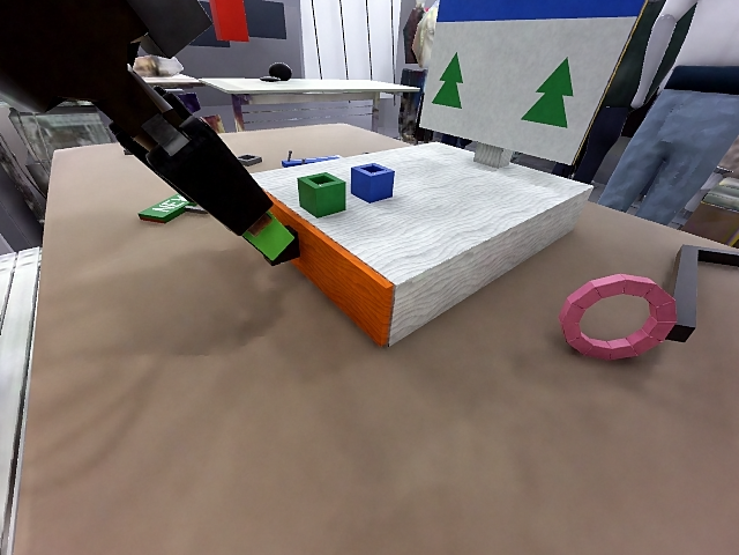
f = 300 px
Query: Which of these two is further from the camera: the spot at [338, 333], the spot at [710, 260]?
Result: spot at [710, 260]
Query: Tell me whether the box at [486, 214] is closer to the camera than the sign at [159, 216]. Answer yes or no.
Result: yes
Query: Let me know the depth of the spot at [408, 261]. (Unit: meters) Number only.
Result: 0.196
Query: Please compute the straight-line distance between the box at [486, 214] and the sign at [159, 216]. (Unit: meters) Number only.
Result: 0.333
